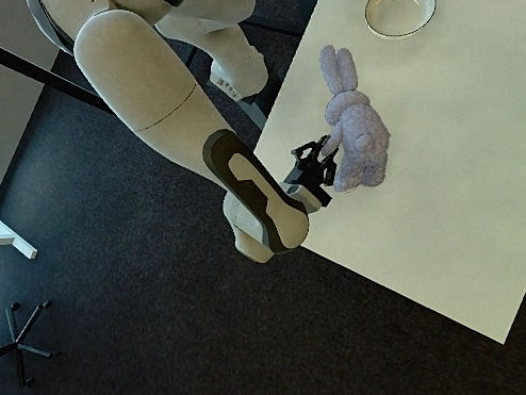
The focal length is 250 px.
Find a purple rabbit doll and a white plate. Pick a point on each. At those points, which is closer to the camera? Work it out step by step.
Purple rabbit doll: pixel (357, 159), depth ≈ 59.8 cm
White plate: pixel (389, 19), depth ≈ 75.5 cm
Comparison: 59.8 < 75.5
Closer to the camera: purple rabbit doll
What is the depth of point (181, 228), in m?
1.78
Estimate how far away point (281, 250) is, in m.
0.43
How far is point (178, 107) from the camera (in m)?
0.31
